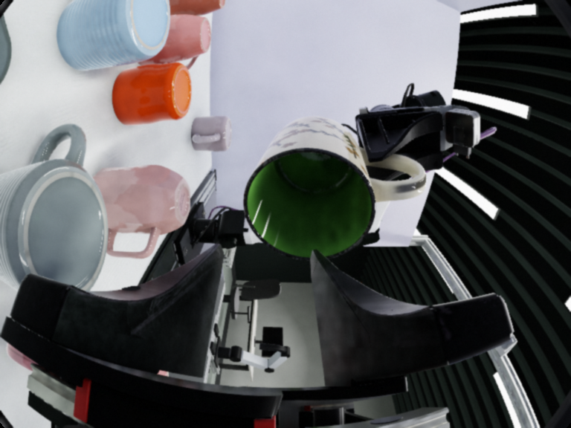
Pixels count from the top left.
Measured from the camera, is the cream mug at [307, 212] farther than the greyish-mauve mug at [215, 139]?
No
Measured from the camera, is pixel [342, 279] farther than the dusty pink mug at [167, 203]?
No
Measured from the camera, is pixel [360, 205] farther than pixel [297, 163]?
No
